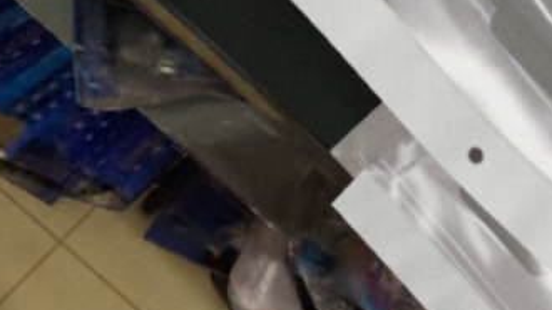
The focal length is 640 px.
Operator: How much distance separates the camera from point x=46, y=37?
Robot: 1.23 m
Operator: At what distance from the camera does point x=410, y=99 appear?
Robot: 0.22 m
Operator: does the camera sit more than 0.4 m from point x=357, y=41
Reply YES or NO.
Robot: NO
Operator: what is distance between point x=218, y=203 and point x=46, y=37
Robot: 0.44 m
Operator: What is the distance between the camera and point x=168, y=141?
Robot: 1.26 m
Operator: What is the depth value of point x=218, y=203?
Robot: 1.27 m
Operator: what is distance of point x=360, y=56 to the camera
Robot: 0.22 m
